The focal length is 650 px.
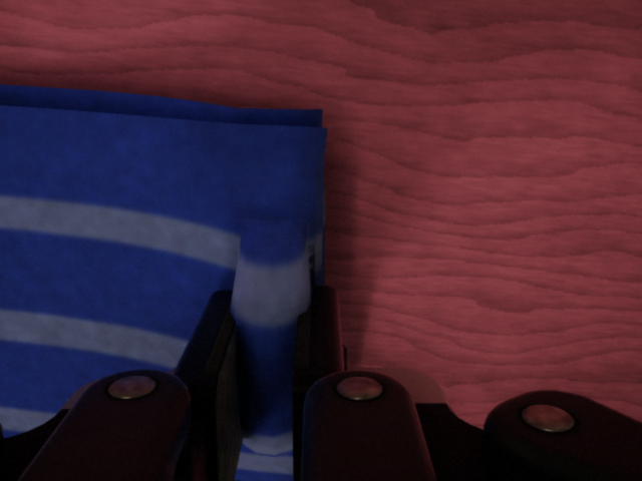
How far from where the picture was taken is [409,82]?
121 millimetres

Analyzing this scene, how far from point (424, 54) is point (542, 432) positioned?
7.8cm

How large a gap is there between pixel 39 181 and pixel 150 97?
26 mm

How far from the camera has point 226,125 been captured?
0.103 m

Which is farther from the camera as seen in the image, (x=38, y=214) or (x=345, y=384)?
(x=38, y=214)

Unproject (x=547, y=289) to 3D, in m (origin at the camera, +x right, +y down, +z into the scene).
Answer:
(0.050, 0.011, 0.142)

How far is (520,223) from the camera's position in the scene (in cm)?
13.5

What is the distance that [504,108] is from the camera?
12.3 cm

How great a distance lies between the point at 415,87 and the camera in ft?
0.398

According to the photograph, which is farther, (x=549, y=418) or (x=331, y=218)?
(x=331, y=218)

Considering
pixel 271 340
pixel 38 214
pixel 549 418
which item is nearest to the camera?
pixel 549 418

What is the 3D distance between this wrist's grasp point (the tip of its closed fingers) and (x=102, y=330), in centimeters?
3.7

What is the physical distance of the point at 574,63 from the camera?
0.393ft

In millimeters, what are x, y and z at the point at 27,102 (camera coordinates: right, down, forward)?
(-52, -24, 115)

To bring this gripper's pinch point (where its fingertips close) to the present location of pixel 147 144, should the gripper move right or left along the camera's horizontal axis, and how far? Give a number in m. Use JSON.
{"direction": "left", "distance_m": 0.021}

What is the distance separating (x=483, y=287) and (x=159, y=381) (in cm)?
8.9

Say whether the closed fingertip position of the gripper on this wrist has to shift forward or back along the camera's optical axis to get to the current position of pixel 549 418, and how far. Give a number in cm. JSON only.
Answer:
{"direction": "back", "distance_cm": 5.3}

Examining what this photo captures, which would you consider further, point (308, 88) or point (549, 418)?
point (308, 88)

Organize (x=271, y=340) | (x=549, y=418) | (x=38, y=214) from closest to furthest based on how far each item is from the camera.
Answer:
(x=549, y=418), (x=271, y=340), (x=38, y=214)

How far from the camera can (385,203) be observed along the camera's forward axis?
0.132 metres

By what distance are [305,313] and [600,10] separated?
2.98 inches

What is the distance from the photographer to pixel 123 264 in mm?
120

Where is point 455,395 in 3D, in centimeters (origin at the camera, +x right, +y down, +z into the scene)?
(3.2, 3.7, 15.5)

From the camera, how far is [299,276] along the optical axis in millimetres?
98

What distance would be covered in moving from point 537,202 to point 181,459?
92 millimetres

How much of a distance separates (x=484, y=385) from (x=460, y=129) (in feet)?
0.210

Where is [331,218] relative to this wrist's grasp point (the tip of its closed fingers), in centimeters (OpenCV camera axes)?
(1.0, -2.2, 1.8)
